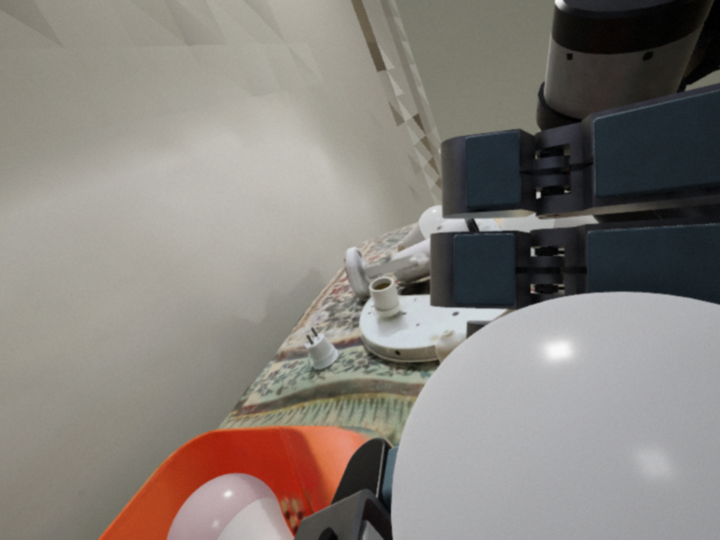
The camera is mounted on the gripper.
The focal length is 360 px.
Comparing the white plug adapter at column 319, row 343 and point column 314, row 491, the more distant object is the white plug adapter at column 319, row 343.
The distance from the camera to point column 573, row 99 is 19.5 cm.
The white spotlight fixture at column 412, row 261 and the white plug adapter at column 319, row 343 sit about 19.8 cm from each other.
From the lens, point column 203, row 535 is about 24.4 cm away.
